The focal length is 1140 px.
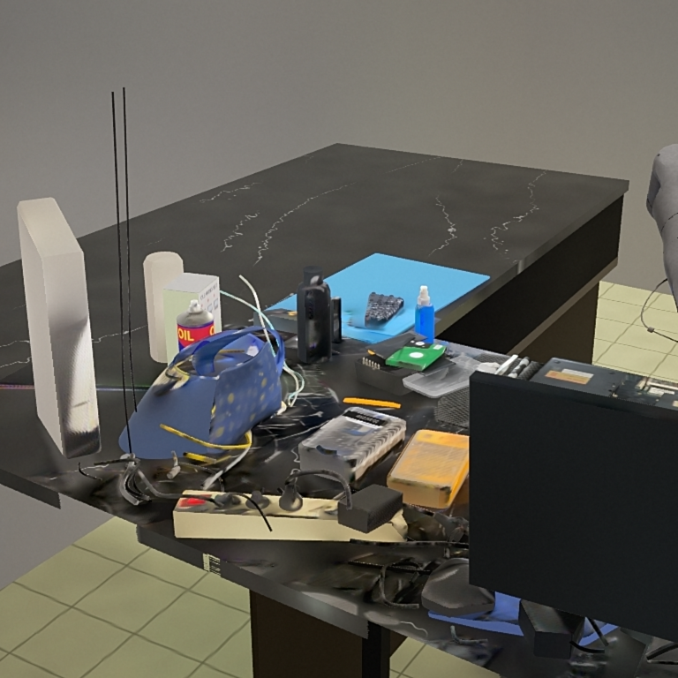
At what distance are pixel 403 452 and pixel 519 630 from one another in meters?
0.407

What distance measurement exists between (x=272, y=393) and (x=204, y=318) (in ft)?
0.564

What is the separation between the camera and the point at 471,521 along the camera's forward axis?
4.385 ft

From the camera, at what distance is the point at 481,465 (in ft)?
4.241

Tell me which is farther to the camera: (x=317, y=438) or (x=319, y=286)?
(x=319, y=286)

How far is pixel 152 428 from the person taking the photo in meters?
1.824

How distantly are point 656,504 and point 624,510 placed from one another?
0.037 m

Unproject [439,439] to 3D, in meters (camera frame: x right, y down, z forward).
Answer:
(0.157, 0.157, 1.793)

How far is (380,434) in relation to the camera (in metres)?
1.797

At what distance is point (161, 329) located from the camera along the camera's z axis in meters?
2.128

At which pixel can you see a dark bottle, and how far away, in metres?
(308, 330), 2.123 metres

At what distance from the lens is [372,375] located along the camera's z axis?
6.733 ft

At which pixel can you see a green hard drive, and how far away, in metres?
(410, 357), 2.037 metres

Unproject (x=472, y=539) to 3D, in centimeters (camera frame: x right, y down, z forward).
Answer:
(15.8, 23.7, 134.9)

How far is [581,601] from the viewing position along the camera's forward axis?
1.316 meters

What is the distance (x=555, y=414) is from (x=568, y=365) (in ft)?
2.832

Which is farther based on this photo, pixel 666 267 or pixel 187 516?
pixel 666 267

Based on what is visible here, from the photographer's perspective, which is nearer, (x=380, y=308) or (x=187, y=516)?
(x=187, y=516)

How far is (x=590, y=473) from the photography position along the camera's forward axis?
1230mm
